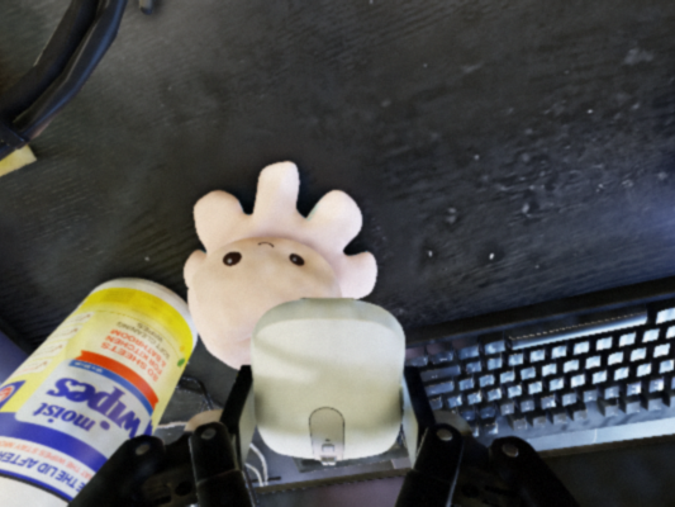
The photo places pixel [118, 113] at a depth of twenty-nine centimetres.
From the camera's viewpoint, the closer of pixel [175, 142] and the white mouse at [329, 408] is the white mouse at [329, 408].
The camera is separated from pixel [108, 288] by thirty-five centimetres.
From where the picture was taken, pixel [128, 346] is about thirty centimetres away.
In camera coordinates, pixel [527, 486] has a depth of eleven centimetres.
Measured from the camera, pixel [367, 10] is twenty-six centimetres away.
